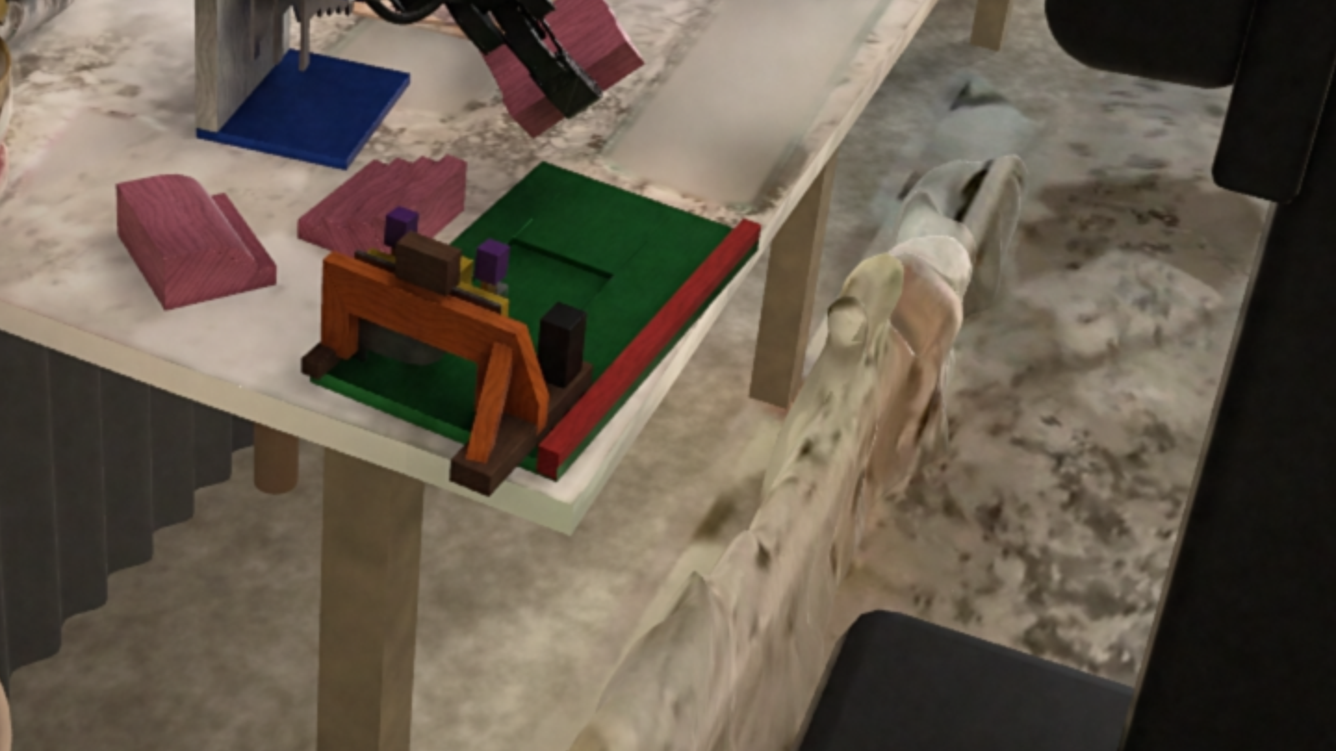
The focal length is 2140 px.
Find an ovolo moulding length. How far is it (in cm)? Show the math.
Location: (173, 238)
Opposite edges: (128, 250), (246, 222)
Apparent size = sqrt((246 - 128)^2 + (250 - 222)^2) = 121 px
Actual size: about 7.5 cm
Distance = focal length * actual size / apparent size = 2140 * 7.5 / 121 = 132.6 cm
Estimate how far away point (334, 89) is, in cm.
154.0
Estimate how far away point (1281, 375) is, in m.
1.285
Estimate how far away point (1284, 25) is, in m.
1.166
